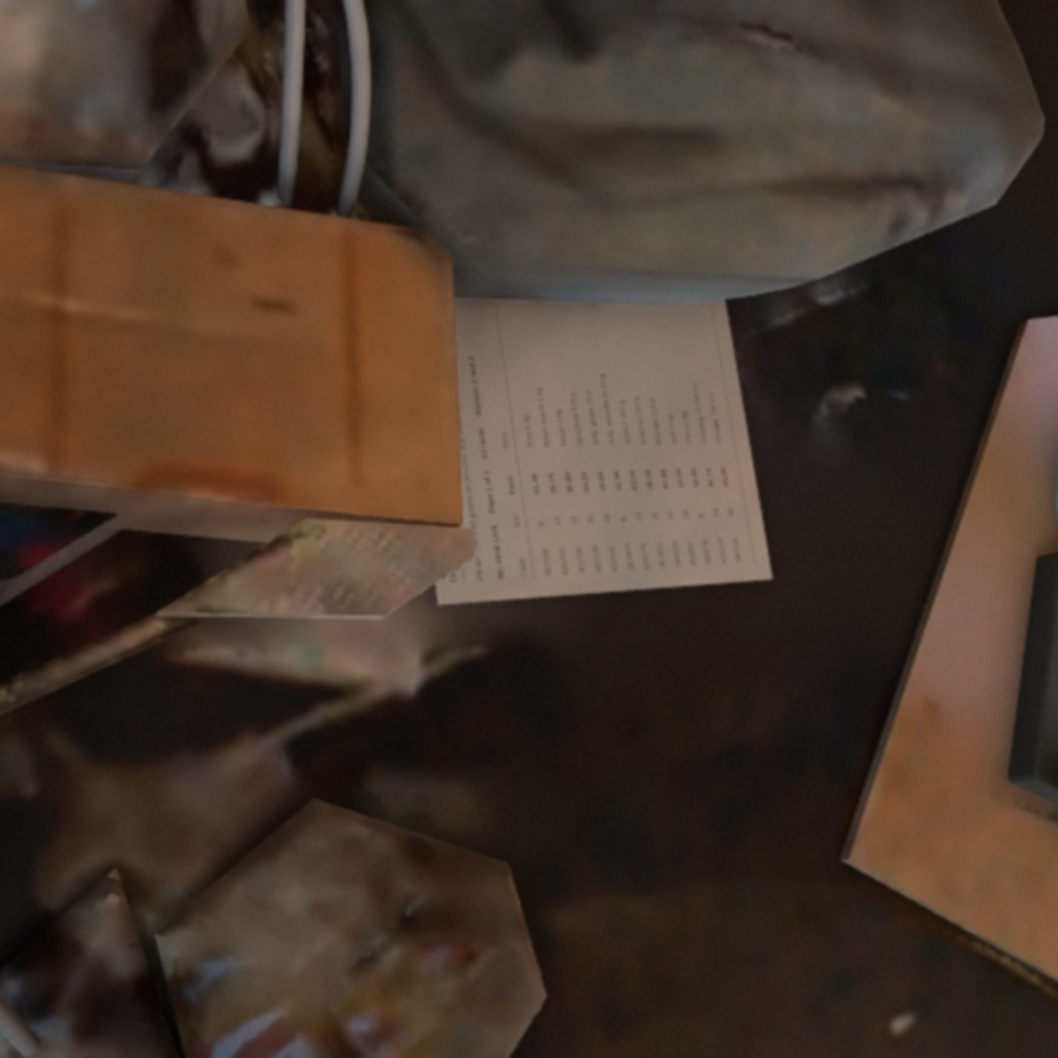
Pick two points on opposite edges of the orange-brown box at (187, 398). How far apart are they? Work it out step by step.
Physical span ≈ 10.0 cm
Edge pixels: (167, 532), (219, 198)
Span in the image = √((219 − 167)² + (532 − 198)²) = 338 px
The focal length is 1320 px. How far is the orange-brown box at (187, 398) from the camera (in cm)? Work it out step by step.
Distance = focal length × physical span ÷ span in the image = 1320 × 10.0 ÷ 338 = 39.1 cm
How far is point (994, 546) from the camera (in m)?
0.611
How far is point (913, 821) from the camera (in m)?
0.560
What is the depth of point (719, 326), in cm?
57.7
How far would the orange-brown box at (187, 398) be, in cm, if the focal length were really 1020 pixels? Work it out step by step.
Distance = focal length × physical span ÷ span in the image = 1020 × 10.0 ÷ 338 = 30.2 cm
